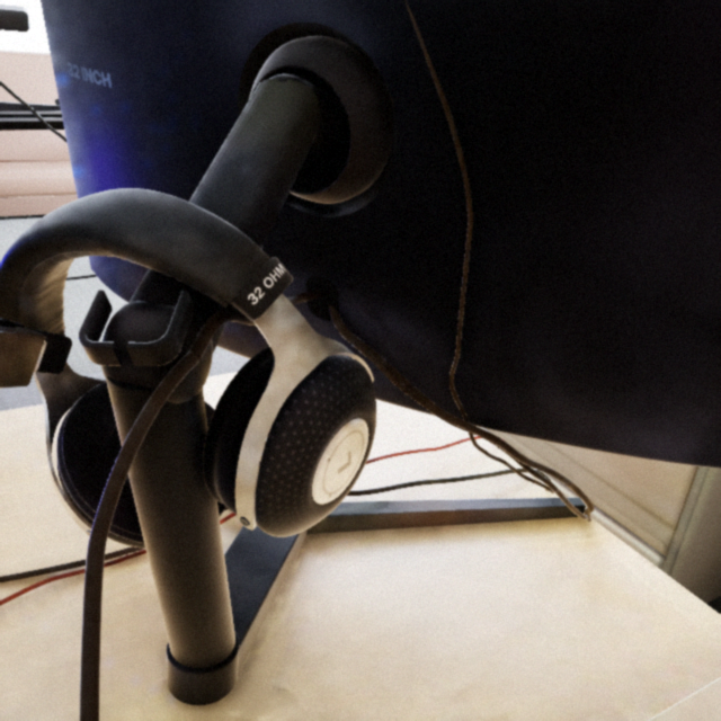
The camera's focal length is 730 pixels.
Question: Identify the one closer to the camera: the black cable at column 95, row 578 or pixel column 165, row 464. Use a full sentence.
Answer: Of the black cable at column 95, row 578 and pixel column 165, row 464, the camera is closer to the black cable at column 95, row 578.

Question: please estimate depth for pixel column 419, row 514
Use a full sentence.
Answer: Along the camera's viewing axis, pixel column 419, row 514 is 0.638 m out.

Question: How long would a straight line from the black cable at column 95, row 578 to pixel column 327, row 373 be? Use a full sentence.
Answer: Between the black cable at column 95, row 578 and pixel column 327, row 373, the distance is 0.139 m.

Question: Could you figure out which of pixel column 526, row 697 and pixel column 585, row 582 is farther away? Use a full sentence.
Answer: Looking at pixel column 526, row 697 and pixel column 585, row 582, the one further back is pixel column 585, row 582.

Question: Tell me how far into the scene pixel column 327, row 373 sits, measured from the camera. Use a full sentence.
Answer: From where the picture was taken, pixel column 327, row 373 is about 0.347 m away.

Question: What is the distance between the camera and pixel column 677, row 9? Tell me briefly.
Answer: Pixel column 677, row 9 is at a depth of 0.370 m.

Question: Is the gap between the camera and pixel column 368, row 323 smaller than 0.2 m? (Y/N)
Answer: N.

